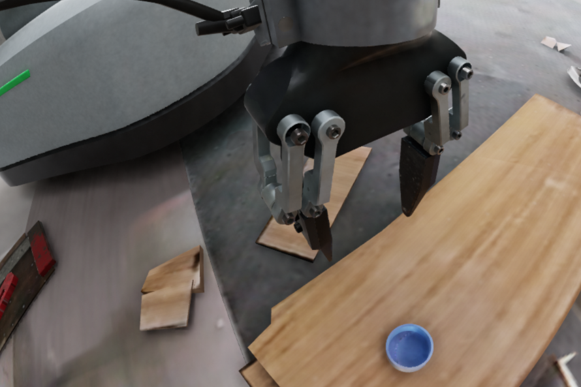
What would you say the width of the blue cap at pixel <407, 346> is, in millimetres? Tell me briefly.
Maybe 32 mm.
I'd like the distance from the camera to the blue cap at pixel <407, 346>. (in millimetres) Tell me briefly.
215 mm from the camera.
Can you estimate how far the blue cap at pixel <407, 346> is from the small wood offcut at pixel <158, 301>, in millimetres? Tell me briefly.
Estimated: 222 mm.
